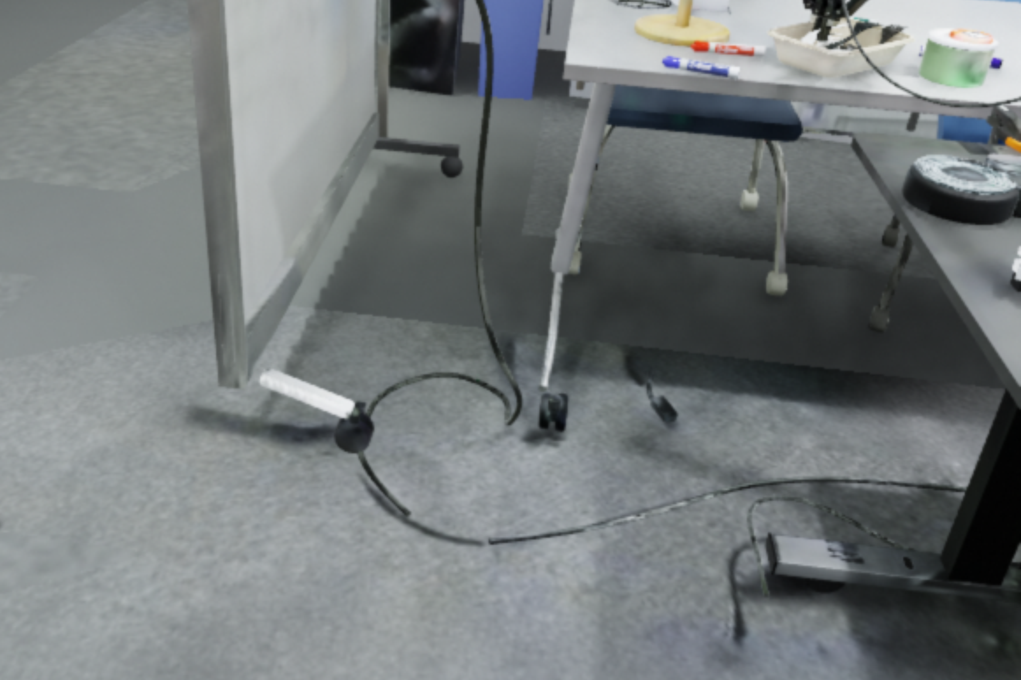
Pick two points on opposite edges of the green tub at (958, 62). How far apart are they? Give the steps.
True size ≈ 6.8 cm
Edge pixels: (951, 86), (962, 42)
Apparent size = √((962 - 951)² + (86 - 42)²) = 45 px
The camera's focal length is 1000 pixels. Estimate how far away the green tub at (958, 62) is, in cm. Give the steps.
Depth = focal length × true size / apparent size = 1000 × 6.8 / 45 = 151.1 cm
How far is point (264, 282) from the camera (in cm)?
201.0
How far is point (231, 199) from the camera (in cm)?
164.3
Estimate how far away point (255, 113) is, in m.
1.83
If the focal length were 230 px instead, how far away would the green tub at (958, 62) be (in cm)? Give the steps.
Depth = focal length × true size / apparent size = 230 × 6.8 / 45 = 34.8 cm
